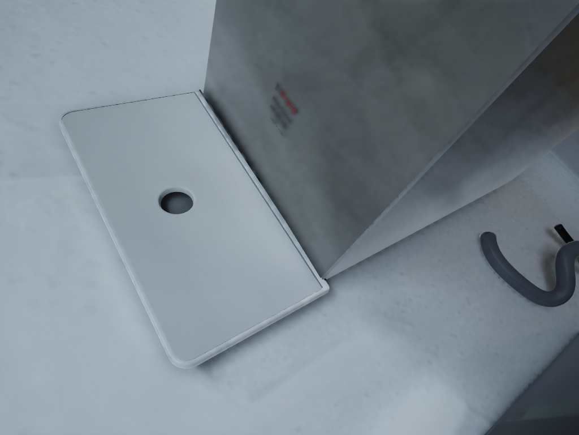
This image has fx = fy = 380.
What's the camera-distance offset of the flat white box at (158,214) beyond point (494,136)?
Answer:
around 6.5 centimeters
Camera distance of point (239,64)?
Answer:
around 23.6 centimeters
From the camera, how far is point (53,183)?
Answer:
around 24.0 centimeters
Which object lies further away from the lens, point (116,99) or point (164,257)?
Answer:
point (116,99)
Please verify whether the lens is less than 10 centimeters from point (526,416).
Answer:
no
